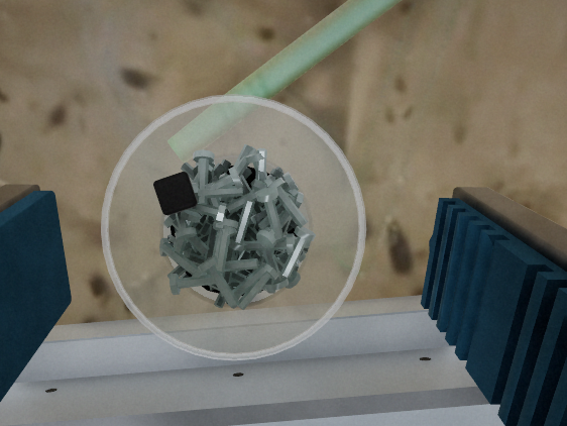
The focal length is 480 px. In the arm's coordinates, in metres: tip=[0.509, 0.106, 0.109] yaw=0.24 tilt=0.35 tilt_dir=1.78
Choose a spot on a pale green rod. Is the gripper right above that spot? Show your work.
Pale green rod: pixel (365, 11)
Spot straight below the gripper: (244, 245)
Offset right in the image ≈ 0.031 m
Offset up in the image ≈ 0.059 m
Image right, in the arm's axes = (cos(yaw), sin(yaw)) = (cos(0.24), sin(0.24)) = (0.971, 0.238)
Image up, in the arm's axes = (-sin(yaw), cos(yaw)) = (-0.238, 0.971)
Move = offset right × image right + offset up × image up = 0.031 × (0.971, 0.238) + 0.059 × (-0.238, 0.971) = (0.016, 0.065) m
Target = tip + move = (0.509, 0.106) + (0.016, 0.065) = (0.525, 0.171) m
Distance to move = √(0.016² + 0.065²) = 0.067 m
Lined up (within 0.02 m)? 0.067 ≥ 0.02, so no
